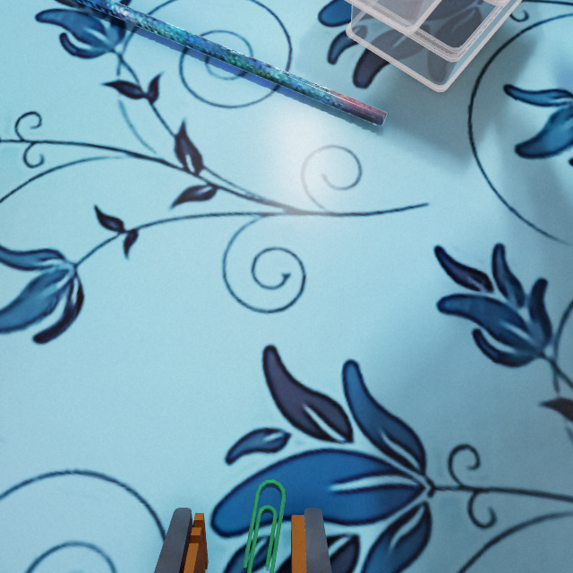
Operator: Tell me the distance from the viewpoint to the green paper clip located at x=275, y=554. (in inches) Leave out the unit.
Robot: 5.3
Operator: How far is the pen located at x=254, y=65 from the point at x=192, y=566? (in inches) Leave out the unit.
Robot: 5.9
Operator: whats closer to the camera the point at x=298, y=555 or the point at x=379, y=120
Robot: point at x=298, y=555
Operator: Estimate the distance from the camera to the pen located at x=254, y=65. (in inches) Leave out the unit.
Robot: 7.1
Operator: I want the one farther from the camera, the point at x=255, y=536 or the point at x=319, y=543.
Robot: point at x=255, y=536
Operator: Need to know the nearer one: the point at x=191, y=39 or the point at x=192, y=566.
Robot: point at x=192, y=566
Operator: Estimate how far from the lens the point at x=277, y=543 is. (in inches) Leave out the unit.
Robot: 5.4
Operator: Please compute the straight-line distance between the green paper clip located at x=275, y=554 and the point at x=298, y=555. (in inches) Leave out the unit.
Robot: 1.1
